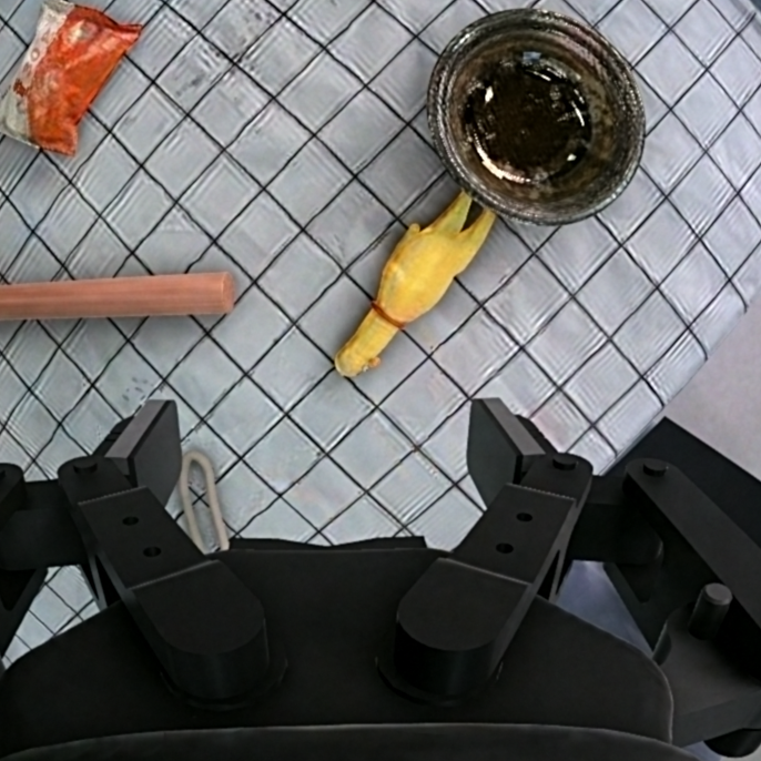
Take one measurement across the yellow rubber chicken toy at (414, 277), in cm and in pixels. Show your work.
Actual size: about 13.2 cm
Edge pixels: (341, 375), (470, 203)
Apparent size = sqrt((470 - 341)^2 + (375 - 203)^2) = 215 px
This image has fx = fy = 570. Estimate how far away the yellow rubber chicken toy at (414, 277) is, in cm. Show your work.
Depth = focal length * actual size / apparent size = 570 * 13.2 / 215 = 35.0 cm
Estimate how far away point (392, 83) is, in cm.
34.5
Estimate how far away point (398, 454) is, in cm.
37.0
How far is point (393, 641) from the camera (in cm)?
6.0
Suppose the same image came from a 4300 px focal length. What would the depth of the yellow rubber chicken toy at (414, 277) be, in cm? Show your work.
Depth = focal length * actual size / apparent size = 4300 * 13.2 / 215 = 264.0 cm
